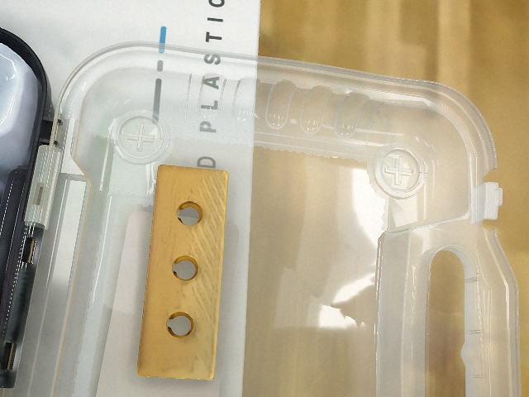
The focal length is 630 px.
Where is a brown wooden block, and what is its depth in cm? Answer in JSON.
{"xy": [172, 246], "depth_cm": 33.8}
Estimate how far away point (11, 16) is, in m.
0.383
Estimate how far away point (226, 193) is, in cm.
35.0
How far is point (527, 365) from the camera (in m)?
0.470
